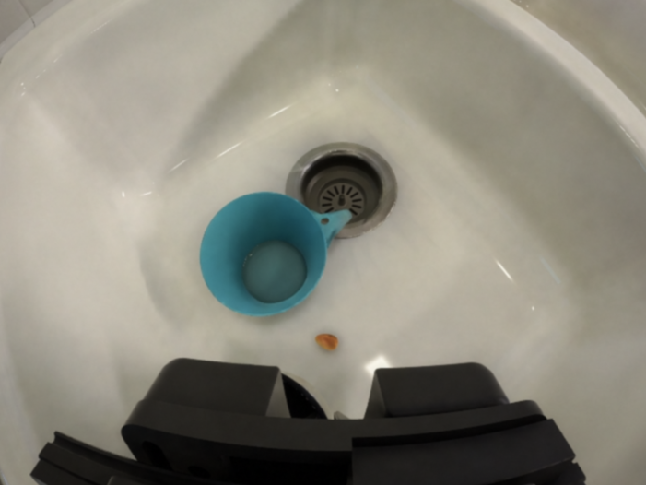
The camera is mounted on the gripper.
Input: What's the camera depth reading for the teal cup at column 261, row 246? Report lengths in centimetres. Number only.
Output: 29.3
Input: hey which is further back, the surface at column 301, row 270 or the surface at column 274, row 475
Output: surface at column 301, row 270
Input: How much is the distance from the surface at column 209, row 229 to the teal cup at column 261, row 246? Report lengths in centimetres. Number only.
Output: 6.4
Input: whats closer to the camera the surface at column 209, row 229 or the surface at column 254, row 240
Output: surface at column 209, row 229
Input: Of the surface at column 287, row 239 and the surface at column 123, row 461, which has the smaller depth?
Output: surface at column 123, row 461
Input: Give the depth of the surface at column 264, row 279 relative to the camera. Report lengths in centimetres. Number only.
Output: 28.3
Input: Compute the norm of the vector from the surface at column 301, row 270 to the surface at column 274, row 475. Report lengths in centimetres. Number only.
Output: 24.8
